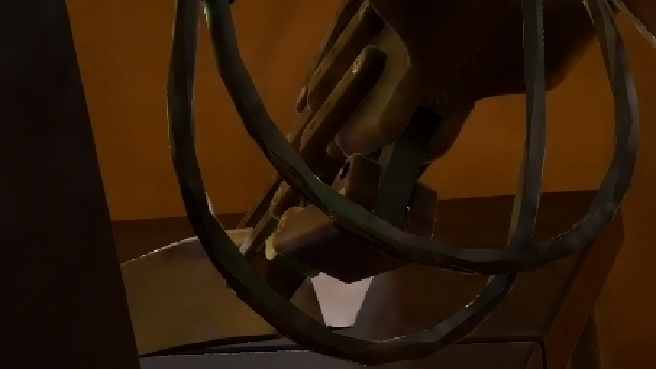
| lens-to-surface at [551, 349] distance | 652 mm |
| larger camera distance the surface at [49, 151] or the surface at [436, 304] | The surface at [436, 304] |
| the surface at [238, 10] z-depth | 942 mm |
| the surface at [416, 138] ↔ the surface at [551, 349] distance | 172 mm |
